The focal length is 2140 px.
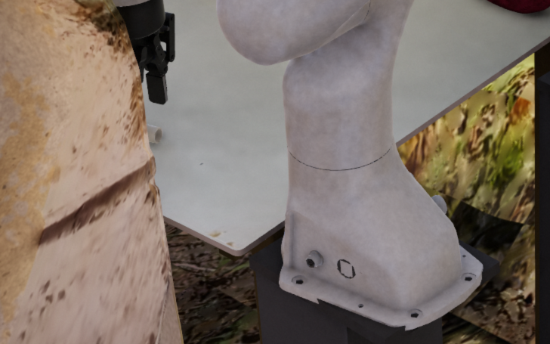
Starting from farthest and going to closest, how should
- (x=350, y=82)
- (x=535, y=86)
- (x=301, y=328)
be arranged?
(x=535, y=86) → (x=301, y=328) → (x=350, y=82)

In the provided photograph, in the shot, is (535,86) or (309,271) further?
(535,86)

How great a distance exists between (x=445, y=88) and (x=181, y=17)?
380mm

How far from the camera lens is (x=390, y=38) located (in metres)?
2.104

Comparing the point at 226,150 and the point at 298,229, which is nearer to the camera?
the point at 298,229

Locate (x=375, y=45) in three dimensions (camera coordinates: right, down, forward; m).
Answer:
(0.099, -0.124, 2.105)

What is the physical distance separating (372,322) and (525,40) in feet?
1.900

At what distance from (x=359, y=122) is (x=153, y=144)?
16.48 inches

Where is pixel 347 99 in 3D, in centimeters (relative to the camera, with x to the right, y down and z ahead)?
(7.1, -7.2, 210.7)

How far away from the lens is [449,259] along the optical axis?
86.03 inches

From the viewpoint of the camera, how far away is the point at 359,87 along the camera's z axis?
2108 millimetres

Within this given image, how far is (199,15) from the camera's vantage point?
2708 millimetres

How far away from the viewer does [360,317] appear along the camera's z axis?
2.169m

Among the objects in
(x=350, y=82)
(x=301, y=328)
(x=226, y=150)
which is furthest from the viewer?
(x=226, y=150)

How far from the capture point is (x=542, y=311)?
2726mm

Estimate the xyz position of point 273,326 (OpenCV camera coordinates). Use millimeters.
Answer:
(-1, 168, 2321)

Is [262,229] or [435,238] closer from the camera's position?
[435,238]

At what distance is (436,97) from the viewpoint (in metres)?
2.514

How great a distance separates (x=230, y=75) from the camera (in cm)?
258.5

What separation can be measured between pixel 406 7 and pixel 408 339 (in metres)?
0.394

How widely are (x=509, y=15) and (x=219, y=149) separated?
1.440ft

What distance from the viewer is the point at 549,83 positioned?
2.498 m

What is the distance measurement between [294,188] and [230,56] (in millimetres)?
459
